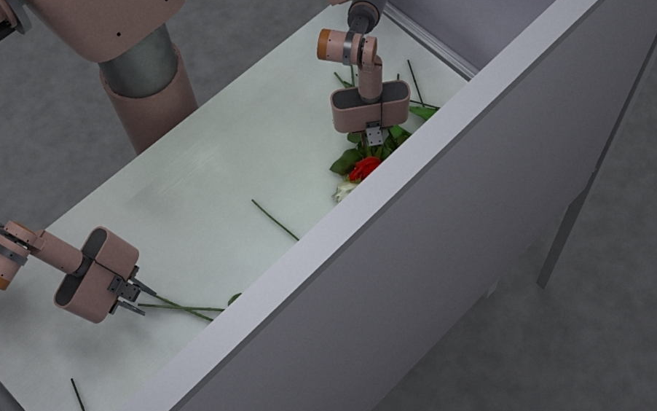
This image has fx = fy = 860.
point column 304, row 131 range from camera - 1.80 m
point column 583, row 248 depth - 2.45 m
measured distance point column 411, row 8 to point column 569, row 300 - 0.96 m
